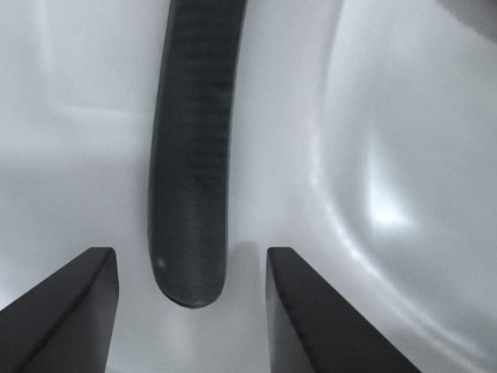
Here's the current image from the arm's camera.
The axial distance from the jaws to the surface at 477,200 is six centimetres.
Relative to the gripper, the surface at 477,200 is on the right.
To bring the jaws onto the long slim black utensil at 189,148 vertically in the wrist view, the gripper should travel two centimetres up.
